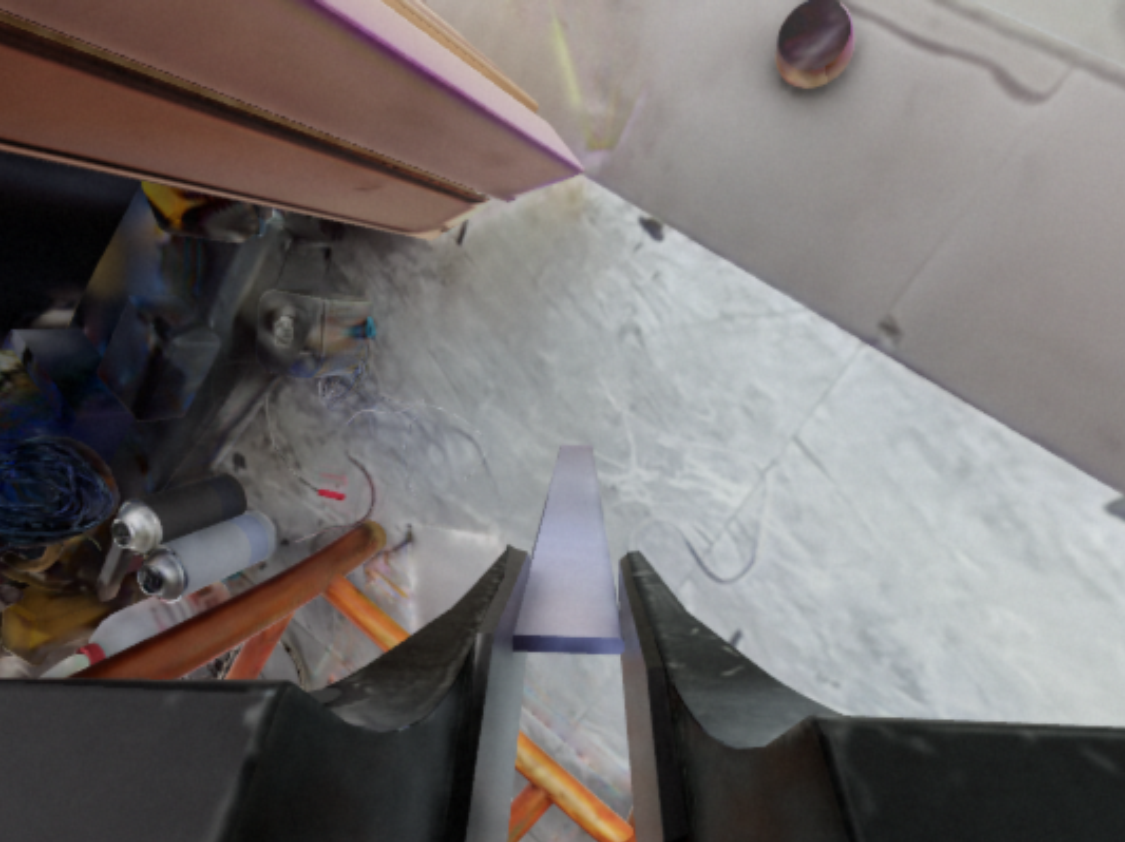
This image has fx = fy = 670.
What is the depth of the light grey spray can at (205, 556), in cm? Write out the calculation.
Physical size ≈ 5.8 cm
Endpoints: (197, 531), (215, 582)
Size in the image = √((215 - 197)² + (582 - 531)²) = 54 px
Depth = focal length × physical size / size in the image = 670 × 5.8 / 54 = 72.0 cm
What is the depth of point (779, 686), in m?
0.078
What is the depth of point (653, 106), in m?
0.558
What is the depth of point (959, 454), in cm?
50.9
